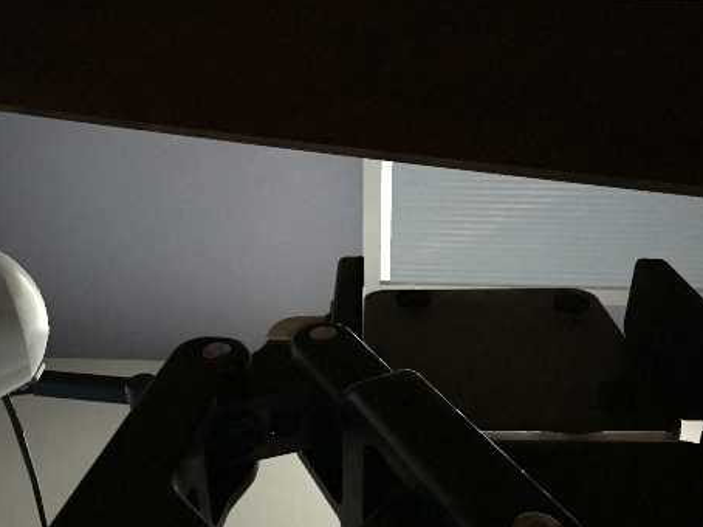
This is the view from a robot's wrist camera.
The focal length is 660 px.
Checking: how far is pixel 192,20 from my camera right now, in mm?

Looks like 78 mm.

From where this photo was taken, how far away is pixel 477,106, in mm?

I'd estimate 63 mm.

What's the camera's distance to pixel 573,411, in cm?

Around 13.9 cm.

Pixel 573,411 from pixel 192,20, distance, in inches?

Best guess: 4.3 in.

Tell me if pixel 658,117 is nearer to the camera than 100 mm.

yes

